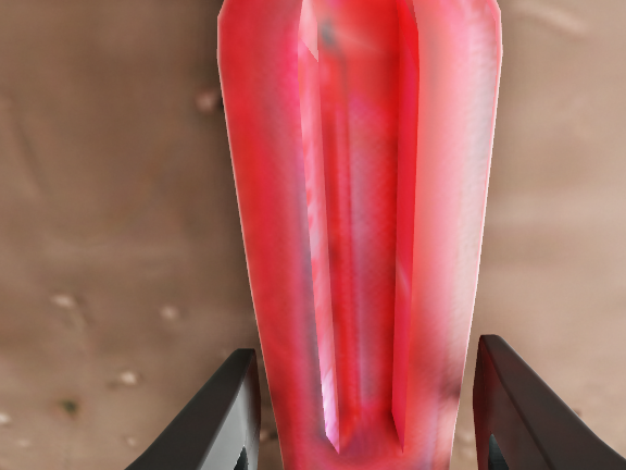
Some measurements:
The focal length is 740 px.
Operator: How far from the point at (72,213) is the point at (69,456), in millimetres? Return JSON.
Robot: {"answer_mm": 57}
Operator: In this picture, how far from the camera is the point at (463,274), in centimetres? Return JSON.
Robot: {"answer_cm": 8.6}
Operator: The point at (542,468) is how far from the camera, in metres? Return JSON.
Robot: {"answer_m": 0.076}
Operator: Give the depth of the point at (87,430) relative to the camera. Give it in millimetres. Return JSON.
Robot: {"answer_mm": 141}
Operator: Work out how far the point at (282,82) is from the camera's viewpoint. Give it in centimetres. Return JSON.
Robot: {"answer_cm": 7.3}
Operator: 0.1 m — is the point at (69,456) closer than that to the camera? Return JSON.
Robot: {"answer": false}
